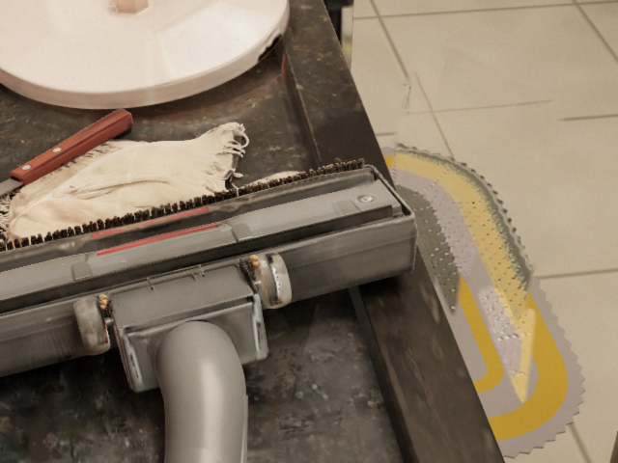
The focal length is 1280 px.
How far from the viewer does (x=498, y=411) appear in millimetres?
1832

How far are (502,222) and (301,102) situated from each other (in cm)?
139.7

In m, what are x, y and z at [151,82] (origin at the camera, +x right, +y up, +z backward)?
(-0.104, 0.098, -0.840)

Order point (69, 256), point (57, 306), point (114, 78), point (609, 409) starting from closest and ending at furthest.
point (57, 306) → point (69, 256) → point (114, 78) → point (609, 409)

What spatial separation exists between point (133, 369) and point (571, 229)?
166.8 centimetres

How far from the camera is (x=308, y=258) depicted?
64.7 centimetres

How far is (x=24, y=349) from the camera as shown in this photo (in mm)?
625

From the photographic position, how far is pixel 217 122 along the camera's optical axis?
851 mm

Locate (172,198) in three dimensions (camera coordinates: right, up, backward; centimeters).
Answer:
(-7.8, 1.9, -73.1)

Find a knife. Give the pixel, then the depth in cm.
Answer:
(72, 150), 80.1 cm

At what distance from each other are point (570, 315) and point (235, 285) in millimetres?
1465

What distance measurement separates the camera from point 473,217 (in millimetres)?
2196

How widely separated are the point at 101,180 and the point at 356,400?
211 millimetres

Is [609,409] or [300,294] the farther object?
[609,409]

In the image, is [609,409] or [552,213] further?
[552,213]

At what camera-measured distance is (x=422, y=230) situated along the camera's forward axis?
216.4 centimetres

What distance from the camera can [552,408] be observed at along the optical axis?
1839 millimetres

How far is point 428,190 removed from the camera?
225.5cm
